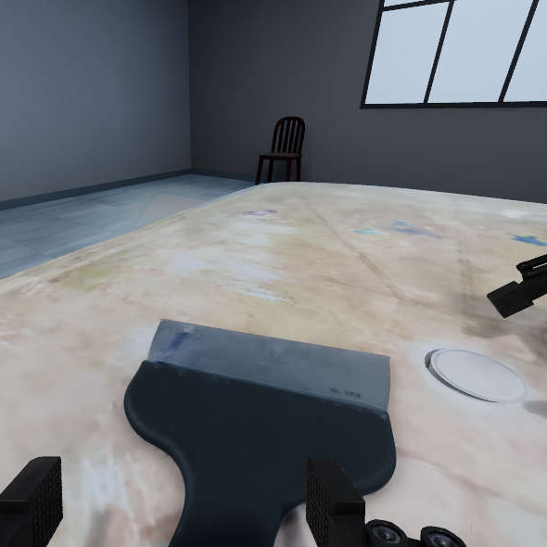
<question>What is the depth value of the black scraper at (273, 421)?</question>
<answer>17.4 cm or so.</answer>
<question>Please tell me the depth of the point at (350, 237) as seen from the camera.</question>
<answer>Its depth is about 49.7 cm.</answer>
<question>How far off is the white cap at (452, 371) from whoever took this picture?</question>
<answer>The camera is 24.8 cm from the white cap at (452, 371).</answer>
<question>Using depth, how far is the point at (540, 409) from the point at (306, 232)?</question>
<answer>I get 33.0 cm.</answer>
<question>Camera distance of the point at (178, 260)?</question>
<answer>Close to 37.6 cm.</answer>
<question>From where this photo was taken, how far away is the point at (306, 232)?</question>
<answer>About 50.7 cm from the camera.</answer>
